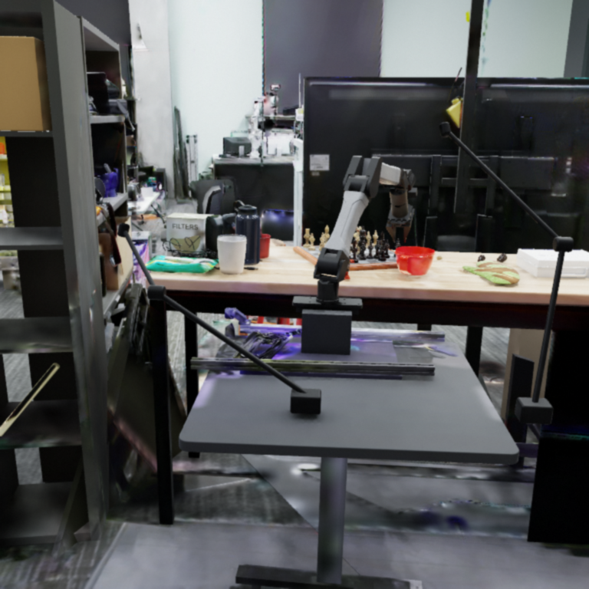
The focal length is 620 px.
What distance separates the red bowl located at column 422, row 258 from the camera?
2.14 metres

Work out how far the surface at column 366, row 179 is from the camera's viewpoint.
1.82 metres

I want to know how far the white cup located at column 232, row 247 is from the red bowl located at column 422, row 258.
0.66 metres

how far between the surface at column 470, row 421 and the surface at column 330, row 481
0.62 metres

depth of the white cup located at column 232, row 247
2.09 metres

Of the surface at column 470, row 421 and the surface at column 330, row 481, which lies nearer to the camera?
the surface at column 470, row 421

What depth does the camera see the surface at column 320, row 508 at?
1.92 metres

Measure the surface at column 439, row 453 to the surface at column 242, row 321, straight line.
0.81 metres

